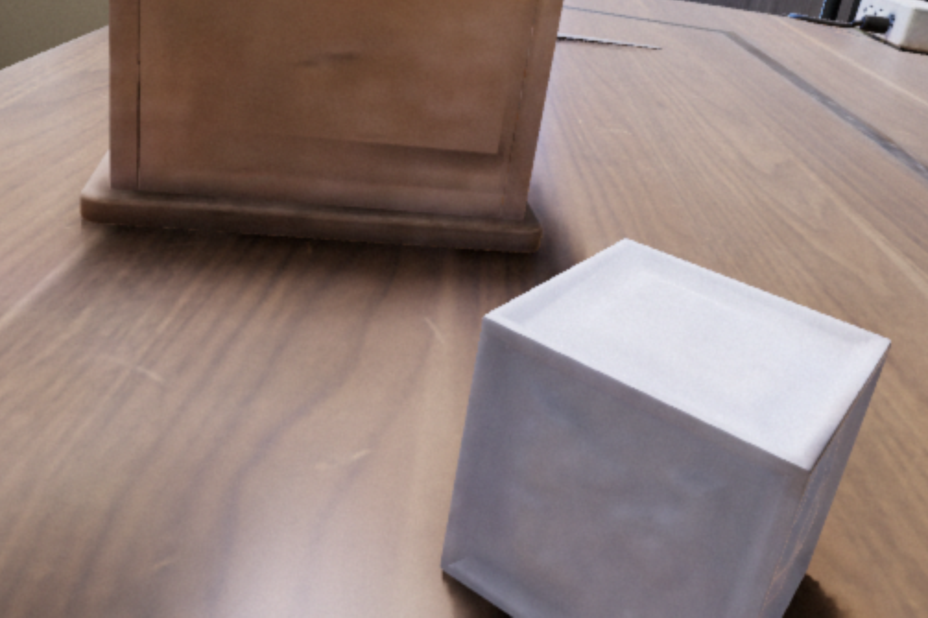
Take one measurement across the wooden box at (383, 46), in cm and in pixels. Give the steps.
Physical span: about 13.4 cm
Endpoints: (108, 27), (553, 58)
Span in the image = sqrt((553 - 108)^2 + (58 - 27)^2) = 446 px
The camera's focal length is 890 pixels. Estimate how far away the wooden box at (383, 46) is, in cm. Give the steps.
Depth = focal length * physical span / span in the image = 890 * 13.4 / 446 = 26.7 cm
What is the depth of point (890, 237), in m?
0.377
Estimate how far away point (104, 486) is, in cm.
17.1
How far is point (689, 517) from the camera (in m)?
0.131
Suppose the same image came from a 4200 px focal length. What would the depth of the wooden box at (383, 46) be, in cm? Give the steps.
Depth = focal length * physical span / span in the image = 4200 * 13.4 / 446 = 126.2 cm
